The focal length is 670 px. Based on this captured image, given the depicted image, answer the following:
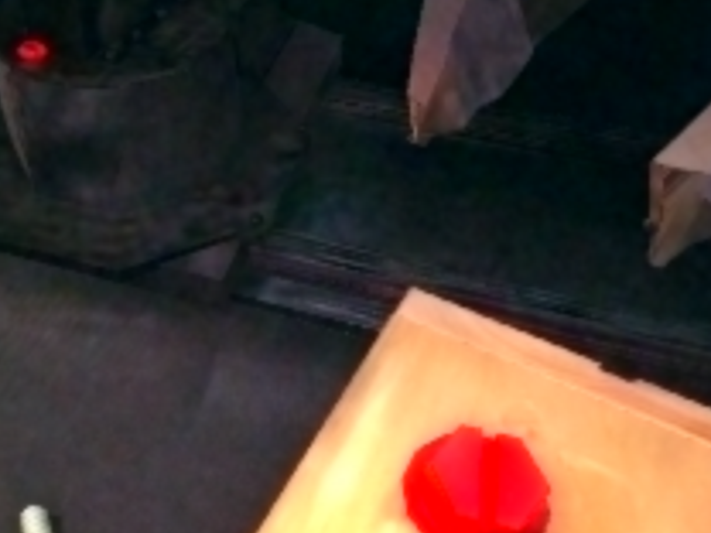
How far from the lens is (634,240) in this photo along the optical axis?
44.5 cm

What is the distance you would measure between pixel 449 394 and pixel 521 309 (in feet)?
0.621

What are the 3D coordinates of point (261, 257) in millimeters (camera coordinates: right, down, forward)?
(-57, -3, 382)

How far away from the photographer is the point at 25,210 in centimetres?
34.0

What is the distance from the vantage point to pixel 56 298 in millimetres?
347

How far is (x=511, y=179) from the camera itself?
1.557 ft

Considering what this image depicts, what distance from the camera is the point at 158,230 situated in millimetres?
341

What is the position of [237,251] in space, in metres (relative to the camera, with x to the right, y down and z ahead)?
(-0.064, -0.007, 0.347)

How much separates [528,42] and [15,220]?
287mm

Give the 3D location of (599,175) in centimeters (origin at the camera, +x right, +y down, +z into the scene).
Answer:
(15.2, -5.5, 48.8)

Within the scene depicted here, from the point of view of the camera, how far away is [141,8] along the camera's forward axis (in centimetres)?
33.9

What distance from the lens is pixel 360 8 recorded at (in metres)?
0.495

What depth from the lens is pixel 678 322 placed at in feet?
1.219

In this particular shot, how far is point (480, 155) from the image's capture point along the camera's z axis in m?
0.490
